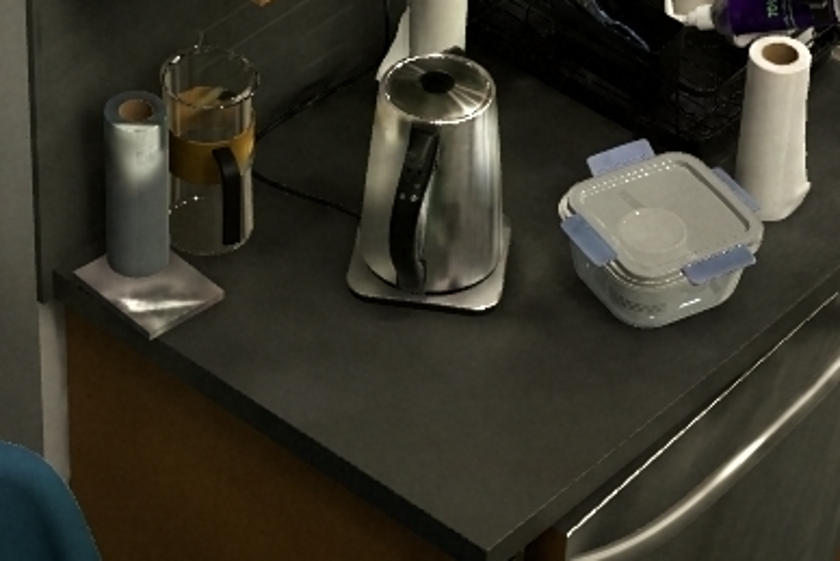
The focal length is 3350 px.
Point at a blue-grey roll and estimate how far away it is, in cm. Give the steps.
Location: (135, 250)
Endpoints: (106, 184), (168, 184)
Apparent span = 168 - 106 = 62 px
Actual span ≈ 6.4 cm
Distance = focal length · actual span / apparent span = 3350 · 6.4 / 62 = 345.8 cm
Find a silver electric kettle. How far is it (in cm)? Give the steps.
Location: (453, 122)
Endpoints: (425, 54), (433, 296)
Apparent span = √((433 - 425)² + (296 - 54)²) = 242 px
Actual span ≈ 25.7 cm
Distance = focal length · actual span / apparent span = 3350 · 25.7 / 242 = 355.8 cm
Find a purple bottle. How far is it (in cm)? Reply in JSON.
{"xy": [780, 5], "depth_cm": 368.1}
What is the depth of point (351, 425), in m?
3.397
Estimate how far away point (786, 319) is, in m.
3.558
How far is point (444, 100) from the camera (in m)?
3.434
